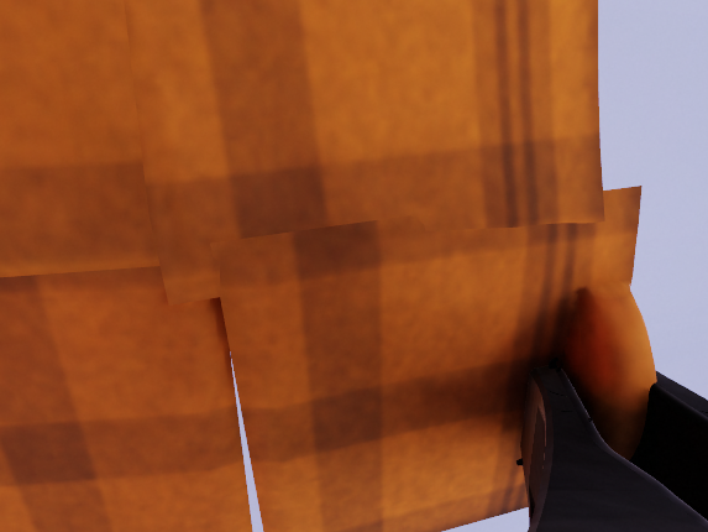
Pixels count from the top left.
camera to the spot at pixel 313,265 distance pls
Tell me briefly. About 93 millimetres.
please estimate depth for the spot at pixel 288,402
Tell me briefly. Somewhere near 105 millimetres.
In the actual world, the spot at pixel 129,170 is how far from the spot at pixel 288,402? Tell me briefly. Close to 47 millimetres.
